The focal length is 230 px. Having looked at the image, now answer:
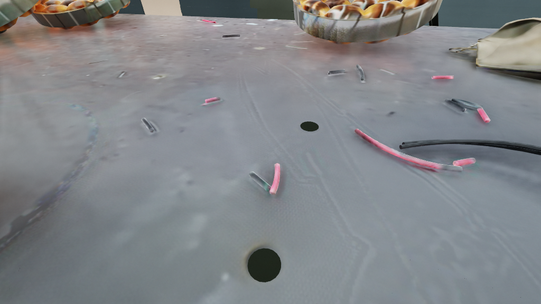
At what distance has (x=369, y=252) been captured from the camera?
0.062 metres

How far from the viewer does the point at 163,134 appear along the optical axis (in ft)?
0.350

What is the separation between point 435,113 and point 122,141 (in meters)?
0.152

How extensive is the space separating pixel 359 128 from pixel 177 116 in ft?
0.297

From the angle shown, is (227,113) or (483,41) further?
(483,41)

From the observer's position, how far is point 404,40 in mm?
226

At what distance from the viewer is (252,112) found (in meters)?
0.122

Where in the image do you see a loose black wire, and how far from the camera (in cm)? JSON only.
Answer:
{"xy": [497, 143], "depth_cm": 8.5}

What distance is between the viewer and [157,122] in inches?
4.52

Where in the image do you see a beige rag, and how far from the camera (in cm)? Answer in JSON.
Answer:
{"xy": [500, 54], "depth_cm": 16.1}

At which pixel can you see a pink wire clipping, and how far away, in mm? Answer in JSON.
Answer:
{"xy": [277, 179], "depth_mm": 80}

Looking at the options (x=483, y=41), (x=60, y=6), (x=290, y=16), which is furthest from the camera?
(x=290, y=16)

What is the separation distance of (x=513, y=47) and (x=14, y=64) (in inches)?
14.70

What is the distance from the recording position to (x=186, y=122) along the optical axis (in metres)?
0.114

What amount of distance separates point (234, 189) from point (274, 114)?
0.174 feet

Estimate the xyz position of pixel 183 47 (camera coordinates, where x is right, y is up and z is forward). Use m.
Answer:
(-0.082, 0.099, 0.218)

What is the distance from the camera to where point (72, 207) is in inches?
2.96

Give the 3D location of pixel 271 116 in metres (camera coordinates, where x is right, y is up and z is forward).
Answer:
(0.000, 0.018, 0.118)

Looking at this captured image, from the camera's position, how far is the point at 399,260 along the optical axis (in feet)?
0.198
